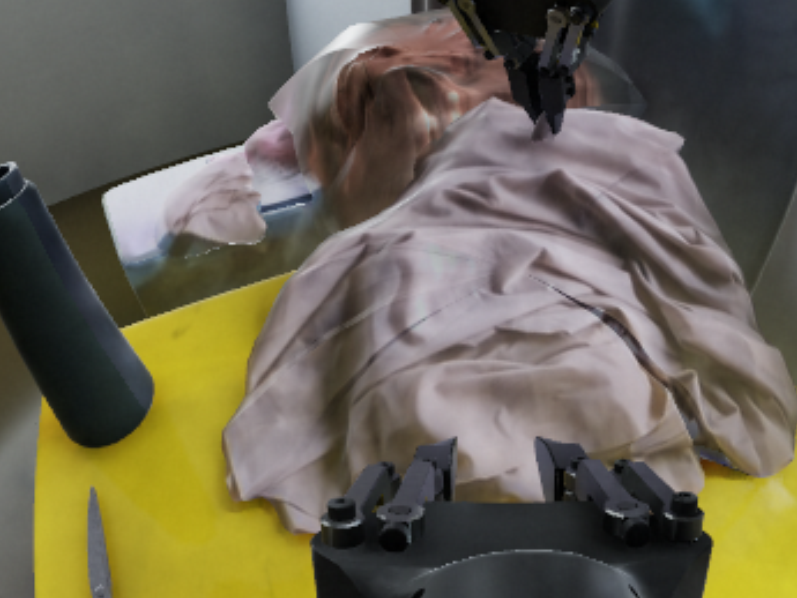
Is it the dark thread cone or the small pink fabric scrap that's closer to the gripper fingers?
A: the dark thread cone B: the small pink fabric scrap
A: the dark thread cone
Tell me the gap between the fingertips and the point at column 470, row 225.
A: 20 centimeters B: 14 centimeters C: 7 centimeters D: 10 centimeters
B: 14 centimeters
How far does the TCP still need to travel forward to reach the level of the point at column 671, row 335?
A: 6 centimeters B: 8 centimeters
B: 8 centimeters
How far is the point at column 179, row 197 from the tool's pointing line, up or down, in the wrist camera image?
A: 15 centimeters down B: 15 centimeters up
B: 15 centimeters up
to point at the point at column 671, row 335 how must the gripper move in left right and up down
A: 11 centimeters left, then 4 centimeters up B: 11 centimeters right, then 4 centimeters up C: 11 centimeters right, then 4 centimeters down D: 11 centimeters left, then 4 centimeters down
B: 11 centimeters right, then 4 centimeters up
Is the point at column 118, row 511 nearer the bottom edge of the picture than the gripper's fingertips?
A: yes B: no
A: yes
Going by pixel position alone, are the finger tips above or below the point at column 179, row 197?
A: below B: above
A: below
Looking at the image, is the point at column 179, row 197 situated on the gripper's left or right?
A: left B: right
A: left
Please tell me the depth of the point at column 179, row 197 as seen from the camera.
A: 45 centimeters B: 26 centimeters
A: 45 centimeters
